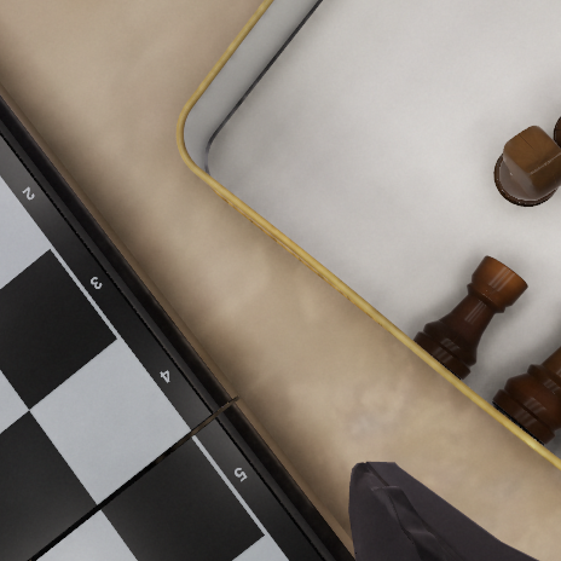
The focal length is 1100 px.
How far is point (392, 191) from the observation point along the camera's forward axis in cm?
30.5

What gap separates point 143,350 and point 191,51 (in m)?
0.088

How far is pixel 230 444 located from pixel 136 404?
28 millimetres

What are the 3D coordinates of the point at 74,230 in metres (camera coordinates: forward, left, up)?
(0.303, 0.058, 0.014)

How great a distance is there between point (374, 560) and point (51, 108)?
0.707 feet

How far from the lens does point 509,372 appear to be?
0.301 m

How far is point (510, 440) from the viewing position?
305mm

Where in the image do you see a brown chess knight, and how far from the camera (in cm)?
[518,177], 27.6 cm

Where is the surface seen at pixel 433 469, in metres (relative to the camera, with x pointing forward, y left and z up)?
(0.307, -0.041, -0.051)

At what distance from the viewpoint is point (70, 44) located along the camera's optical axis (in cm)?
32.1

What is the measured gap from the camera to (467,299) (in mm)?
293

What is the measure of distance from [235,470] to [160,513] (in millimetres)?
23

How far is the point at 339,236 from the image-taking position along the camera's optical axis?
30.7cm

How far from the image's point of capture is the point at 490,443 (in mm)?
306

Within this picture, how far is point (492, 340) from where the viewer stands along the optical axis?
0.990ft
